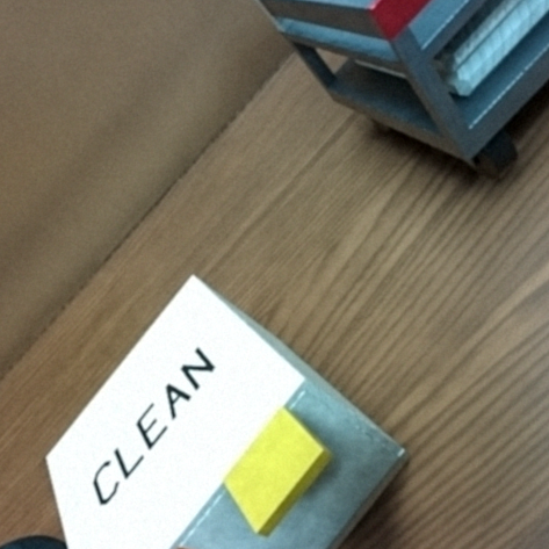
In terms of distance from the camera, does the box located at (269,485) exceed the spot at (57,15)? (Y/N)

N

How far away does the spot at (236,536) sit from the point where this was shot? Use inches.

7.2 in

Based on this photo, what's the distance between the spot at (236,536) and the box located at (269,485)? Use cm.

3.8 cm

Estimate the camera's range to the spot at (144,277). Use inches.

18.6 in

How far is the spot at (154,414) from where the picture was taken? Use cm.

22.1 cm

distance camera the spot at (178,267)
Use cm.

44.3 cm

